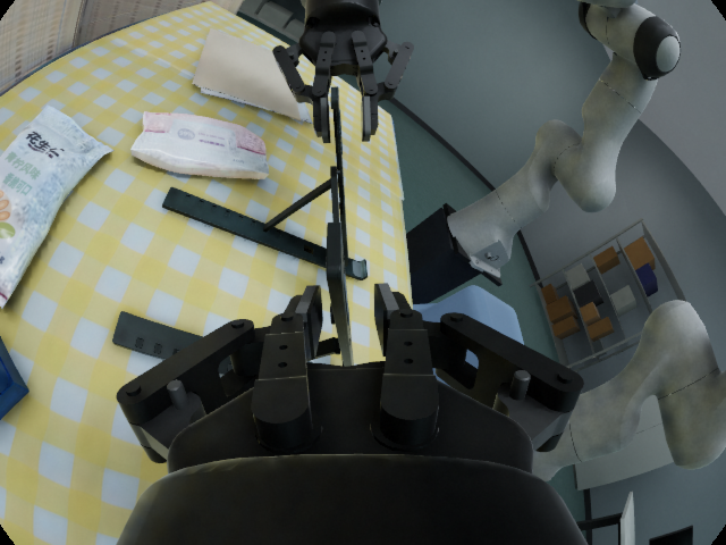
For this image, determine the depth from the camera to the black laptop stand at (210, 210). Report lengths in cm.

29.8

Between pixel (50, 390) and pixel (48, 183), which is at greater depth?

pixel (48, 183)

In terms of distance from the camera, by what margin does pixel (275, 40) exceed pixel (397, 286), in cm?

19.8

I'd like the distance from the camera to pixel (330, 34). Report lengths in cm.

21.5

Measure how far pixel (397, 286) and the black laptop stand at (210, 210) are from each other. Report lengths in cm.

28.7

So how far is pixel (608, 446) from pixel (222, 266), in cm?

54.6

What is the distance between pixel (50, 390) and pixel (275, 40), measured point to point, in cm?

91.3

